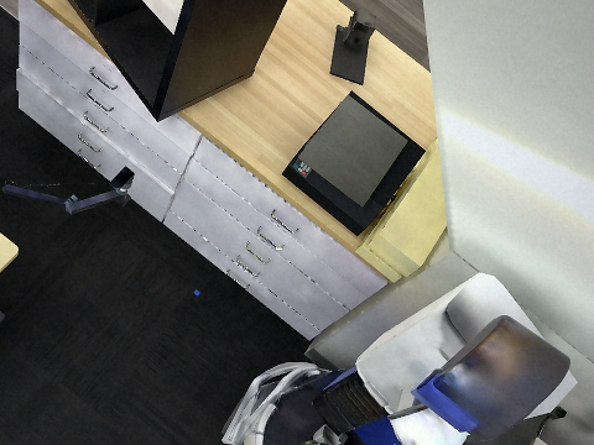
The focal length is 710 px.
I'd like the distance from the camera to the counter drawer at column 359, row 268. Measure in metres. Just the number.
2.34
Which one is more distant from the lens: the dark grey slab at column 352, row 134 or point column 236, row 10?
dark grey slab at column 352, row 134
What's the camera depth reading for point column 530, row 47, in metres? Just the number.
1.47
